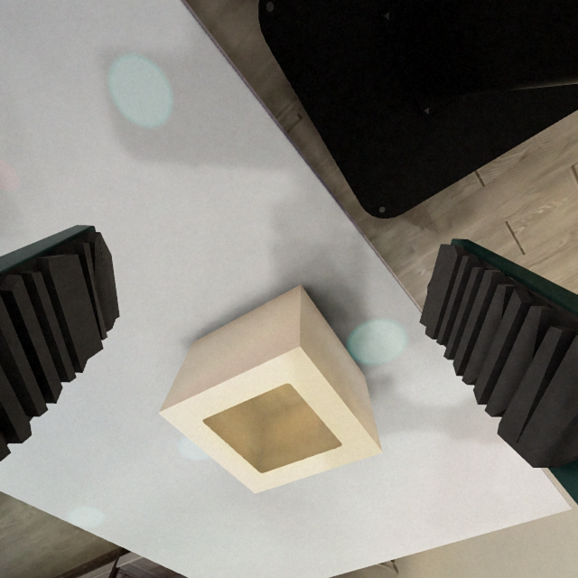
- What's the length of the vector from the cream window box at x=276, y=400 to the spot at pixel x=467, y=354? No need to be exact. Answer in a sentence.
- The cream window box at x=276, y=400 and the spot at pixel x=467, y=354 are 0.17 metres apart.
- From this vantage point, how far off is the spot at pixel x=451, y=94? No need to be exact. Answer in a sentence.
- Measured from the camera, the spot at pixel x=451, y=94 is 0.46 metres away.
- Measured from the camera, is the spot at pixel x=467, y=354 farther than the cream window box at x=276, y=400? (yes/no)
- no
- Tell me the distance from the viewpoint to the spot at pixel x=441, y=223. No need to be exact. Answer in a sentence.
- In camera coordinates, the spot at pixel x=441, y=223 has a depth of 1.06 metres.
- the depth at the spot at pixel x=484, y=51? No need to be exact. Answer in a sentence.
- The image puts the spot at pixel x=484, y=51 at a depth of 0.34 metres.
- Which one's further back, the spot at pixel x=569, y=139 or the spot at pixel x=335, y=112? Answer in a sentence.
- Between the spot at pixel x=335, y=112 and the spot at pixel x=569, y=139, the one that lies farther from the camera is the spot at pixel x=569, y=139.
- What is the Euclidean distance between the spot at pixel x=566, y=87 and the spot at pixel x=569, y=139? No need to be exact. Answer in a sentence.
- The actual distance between the spot at pixel x=566, y=87 and the spot at pixel x=569, y=139 is close to 0.52 metres.
